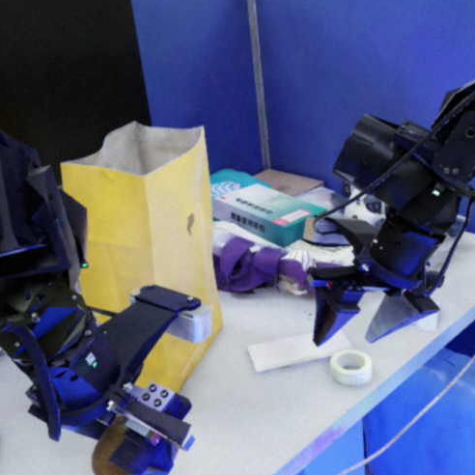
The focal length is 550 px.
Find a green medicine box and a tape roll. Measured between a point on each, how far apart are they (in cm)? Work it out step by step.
Green medicine box: at (267, 209), depth: about 84.2 cm
Tape roll: at (343, 378), depth: about 61.1 cm
Difference in the image plane: about 20.7 cm
Depth difference = 84.2 - 61.1 = 23.1 cm
Total distance = sqrt(difference in the image plane^2 + depth difference^2) = sqrt(20.7^2 + 23.1^2) = 31.0 cm
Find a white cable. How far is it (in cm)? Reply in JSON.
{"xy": [368, 459], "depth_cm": 61.5}
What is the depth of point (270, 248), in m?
0.810
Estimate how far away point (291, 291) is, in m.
0.797
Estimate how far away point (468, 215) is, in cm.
48.2
